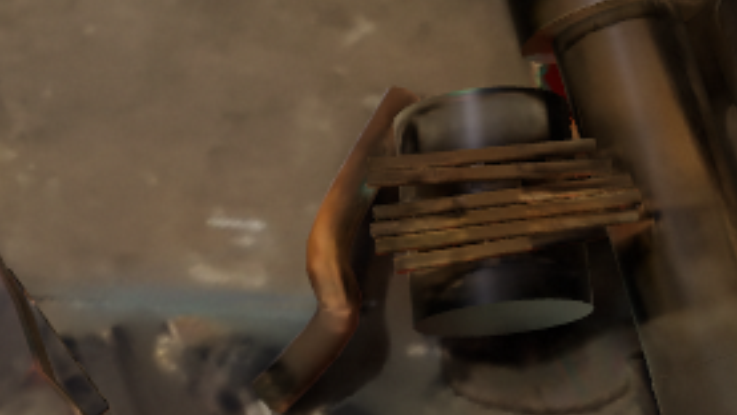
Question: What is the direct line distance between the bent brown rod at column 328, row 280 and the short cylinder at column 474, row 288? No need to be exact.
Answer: Approx. 12 centimeters.

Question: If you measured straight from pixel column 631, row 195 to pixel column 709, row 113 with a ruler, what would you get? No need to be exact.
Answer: Approx. 10 centimeters.

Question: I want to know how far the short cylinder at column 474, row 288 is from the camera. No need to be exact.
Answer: Approx. 117 centimeters.

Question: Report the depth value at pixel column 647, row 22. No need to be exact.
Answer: Approx. 122 centimeters.

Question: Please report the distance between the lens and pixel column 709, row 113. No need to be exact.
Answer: Approx. 123 centimeters.

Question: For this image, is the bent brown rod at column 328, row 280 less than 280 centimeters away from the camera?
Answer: Yes.

